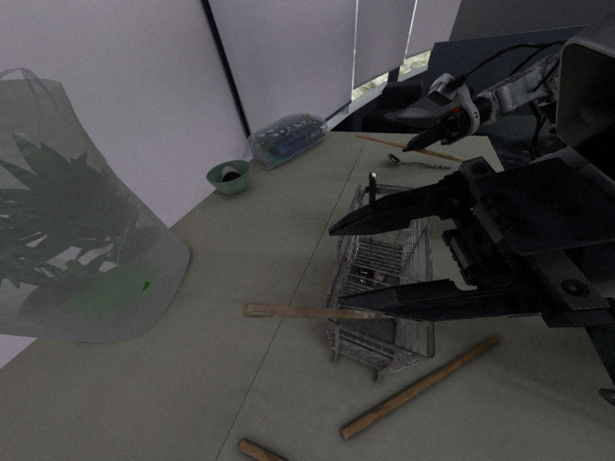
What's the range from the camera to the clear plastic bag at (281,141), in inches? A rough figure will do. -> 23
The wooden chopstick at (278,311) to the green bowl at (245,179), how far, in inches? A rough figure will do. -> 19
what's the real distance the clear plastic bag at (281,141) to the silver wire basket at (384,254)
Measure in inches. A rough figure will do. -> 19
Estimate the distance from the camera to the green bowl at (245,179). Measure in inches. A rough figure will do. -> 21
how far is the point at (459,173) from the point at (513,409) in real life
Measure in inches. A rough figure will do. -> 12
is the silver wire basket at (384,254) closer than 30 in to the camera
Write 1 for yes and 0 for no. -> 1
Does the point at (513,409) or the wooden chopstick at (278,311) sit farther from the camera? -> point at (513,409)
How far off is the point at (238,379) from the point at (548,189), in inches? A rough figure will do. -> 13
